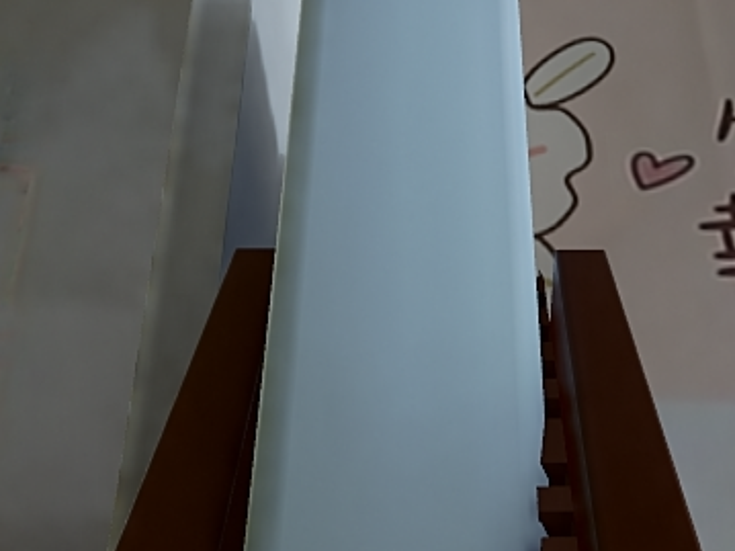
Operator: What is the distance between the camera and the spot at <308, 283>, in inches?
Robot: 2.5 inches
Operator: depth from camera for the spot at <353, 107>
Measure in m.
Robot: 0.073 meters
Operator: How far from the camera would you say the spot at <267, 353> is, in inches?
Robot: 2.5 inches
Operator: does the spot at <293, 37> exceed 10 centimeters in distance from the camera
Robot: Yes
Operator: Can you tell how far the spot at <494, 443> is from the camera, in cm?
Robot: 6.4 centimeters
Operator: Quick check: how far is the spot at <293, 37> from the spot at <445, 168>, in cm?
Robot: 13.0 centimeters
